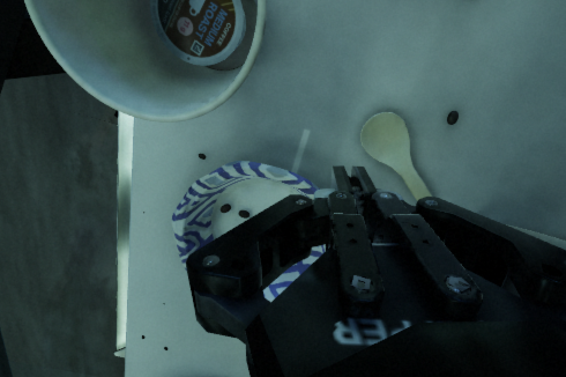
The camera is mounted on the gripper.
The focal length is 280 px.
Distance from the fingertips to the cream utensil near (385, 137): 8.7 centimeters.
